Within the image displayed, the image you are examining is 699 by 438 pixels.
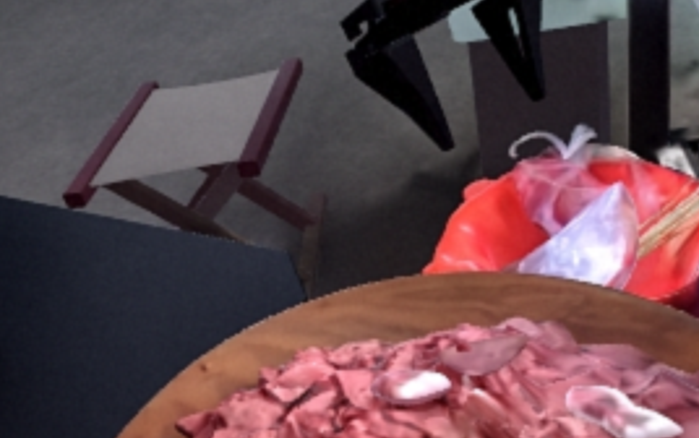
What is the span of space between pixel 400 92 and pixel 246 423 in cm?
23.0

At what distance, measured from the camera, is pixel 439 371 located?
24.35 inches

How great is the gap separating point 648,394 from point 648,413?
28 millimetres

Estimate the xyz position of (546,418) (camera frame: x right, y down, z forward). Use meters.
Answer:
(0.111, 0.113, 0.580)

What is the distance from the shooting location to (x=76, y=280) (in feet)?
3.51

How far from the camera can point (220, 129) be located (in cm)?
132.3

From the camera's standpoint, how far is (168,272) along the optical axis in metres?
1.05

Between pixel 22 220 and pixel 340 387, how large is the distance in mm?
672

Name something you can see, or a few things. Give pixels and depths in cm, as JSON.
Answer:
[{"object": "stool", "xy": [228, 142], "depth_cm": 128.5}]

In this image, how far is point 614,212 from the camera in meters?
0.97

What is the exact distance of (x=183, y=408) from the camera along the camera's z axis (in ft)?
2.31

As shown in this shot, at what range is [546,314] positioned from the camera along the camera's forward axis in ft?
2.37

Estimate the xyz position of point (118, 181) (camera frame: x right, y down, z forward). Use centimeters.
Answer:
(-28.7, -4.7, 127.2)

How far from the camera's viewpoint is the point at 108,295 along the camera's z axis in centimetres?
103.5
